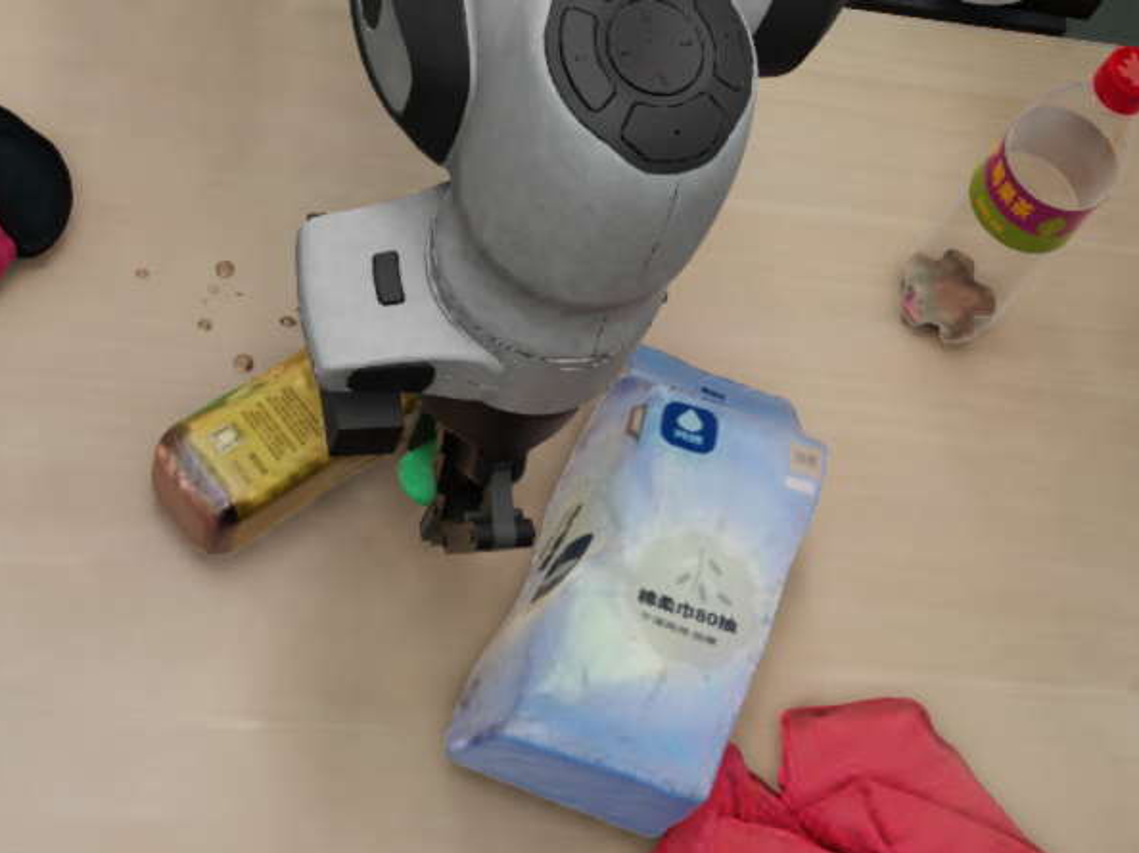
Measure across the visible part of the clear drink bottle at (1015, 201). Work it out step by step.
Actual size ≈ 6.1 cm
Endpoints: (976, 169), (1067, 243)
Size in the image = sqrt((1067 - 976)^2 + (243 - 169)^2) = 117 px
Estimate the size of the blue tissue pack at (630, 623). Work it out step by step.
Actual size ≈ 24.5 cm
Endpoints: (561, 804), (726, 379)
Size in the image = sqrt((726 - 561)^2 + (804 - 379)^2) = 456 px
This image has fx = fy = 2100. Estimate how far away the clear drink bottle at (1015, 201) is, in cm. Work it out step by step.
Depth = focal length * actual size / size in the image = 2100 * 6.1 / 117 = 109.5 cm
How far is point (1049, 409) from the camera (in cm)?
120.6
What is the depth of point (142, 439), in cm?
106.4
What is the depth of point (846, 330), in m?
1.191
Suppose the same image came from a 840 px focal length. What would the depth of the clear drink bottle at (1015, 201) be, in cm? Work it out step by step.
Depth = focal length * actual size / size in the image = 840 * 6.1 / 117 = 43.8 cm
